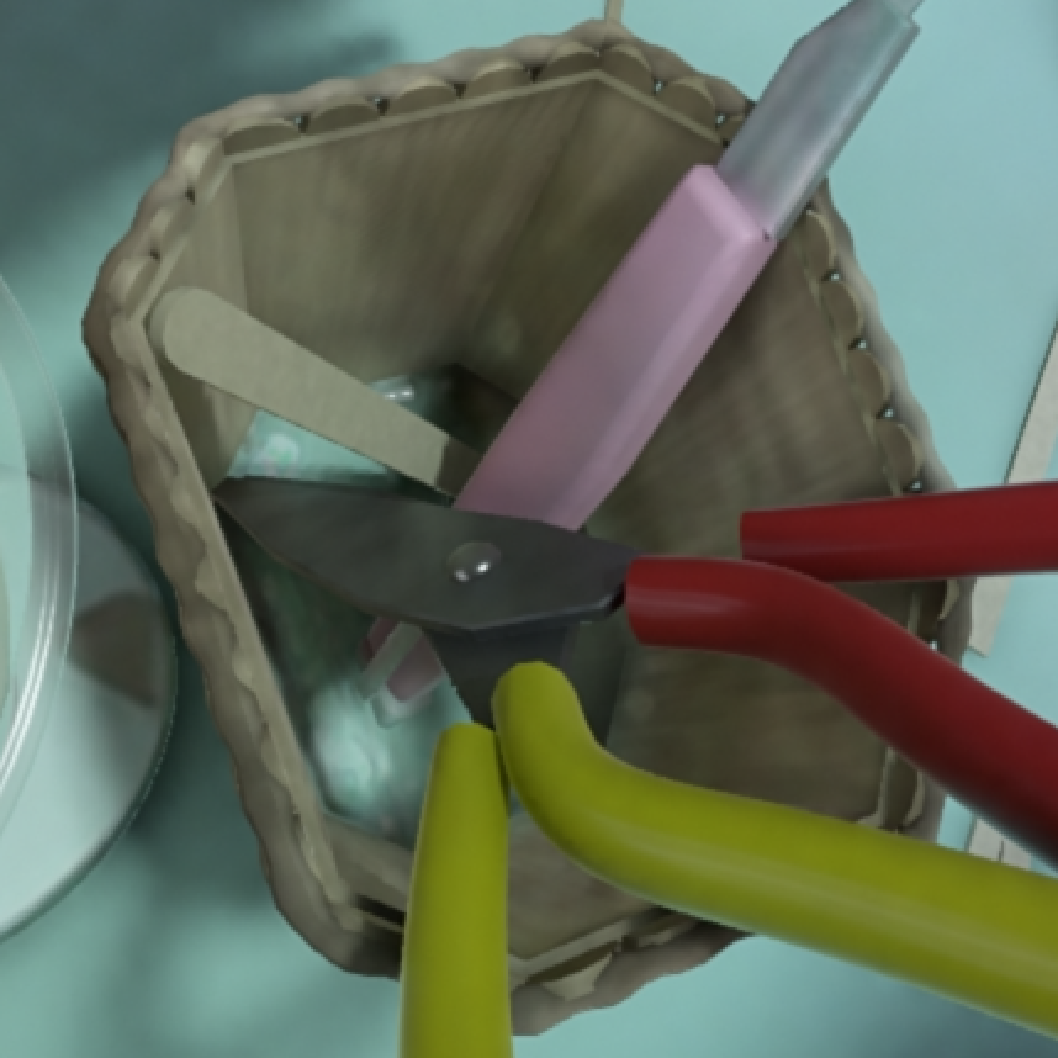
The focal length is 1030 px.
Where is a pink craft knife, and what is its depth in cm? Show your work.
Location: (642, 299)
Opposite edges: (671, 192), (769, 257)
Apparent span = √((769 - 671)² + (257 - 192)²) = 118 px
Actual span ≈ 1.5 cm
Distance from the camera = focal length · actual span / apparent span = 1030 · 1.5 / 118 = 13.1 cm
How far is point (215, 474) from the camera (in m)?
0.190
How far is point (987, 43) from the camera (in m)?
0.329
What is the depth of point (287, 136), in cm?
12.4
